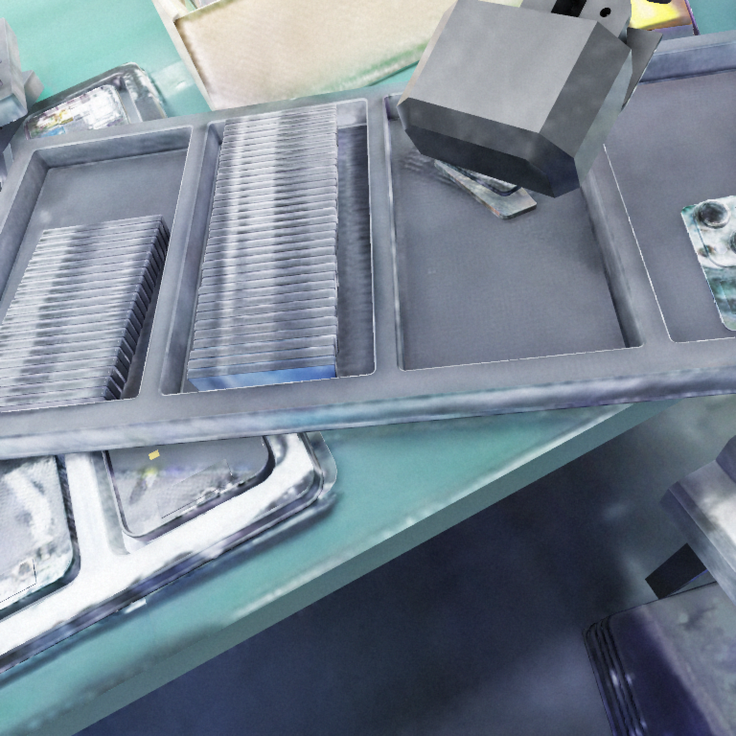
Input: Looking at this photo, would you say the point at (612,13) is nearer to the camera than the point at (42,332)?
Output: Yes.
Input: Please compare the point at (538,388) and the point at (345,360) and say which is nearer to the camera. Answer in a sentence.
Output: The point at (538,388) is closest.
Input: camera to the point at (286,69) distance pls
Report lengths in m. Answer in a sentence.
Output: It's about 0.353 meters away.
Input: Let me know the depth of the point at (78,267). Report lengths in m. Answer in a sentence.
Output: It's 0.298 meters away.
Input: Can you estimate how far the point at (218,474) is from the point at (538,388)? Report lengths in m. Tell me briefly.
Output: Best guess: 0.138 meters.
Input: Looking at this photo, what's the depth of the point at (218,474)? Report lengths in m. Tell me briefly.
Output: 0.254 meters.
